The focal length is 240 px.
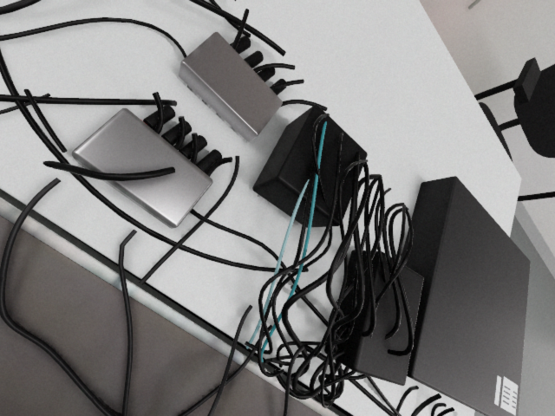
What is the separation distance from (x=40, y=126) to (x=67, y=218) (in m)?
0.076

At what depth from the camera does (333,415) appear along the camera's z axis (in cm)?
29.2

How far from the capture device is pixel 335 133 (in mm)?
262

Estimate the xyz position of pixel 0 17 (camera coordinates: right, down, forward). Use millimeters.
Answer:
(-216, -148, 176)

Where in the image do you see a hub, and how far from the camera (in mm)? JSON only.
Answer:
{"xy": [212, 68], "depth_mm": 236}

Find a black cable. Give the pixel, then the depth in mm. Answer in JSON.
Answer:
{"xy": [31, 204], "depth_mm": 160}

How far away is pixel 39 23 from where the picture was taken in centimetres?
18.8

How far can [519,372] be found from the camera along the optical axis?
43.3cm

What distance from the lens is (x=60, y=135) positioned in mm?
188

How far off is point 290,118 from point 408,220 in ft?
0.624

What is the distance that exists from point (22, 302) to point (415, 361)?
0.392 m

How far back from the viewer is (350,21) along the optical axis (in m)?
0.392

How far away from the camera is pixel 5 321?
15.5cm

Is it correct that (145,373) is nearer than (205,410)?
Yes

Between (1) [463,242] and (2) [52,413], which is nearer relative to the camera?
(2) [52,413]

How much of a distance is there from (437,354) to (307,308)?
7.27 inches

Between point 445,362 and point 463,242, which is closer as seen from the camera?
point 445,362

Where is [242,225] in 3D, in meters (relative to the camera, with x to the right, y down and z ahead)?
(-0.040, 0.019, 0.262)

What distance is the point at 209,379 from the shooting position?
0.223 m
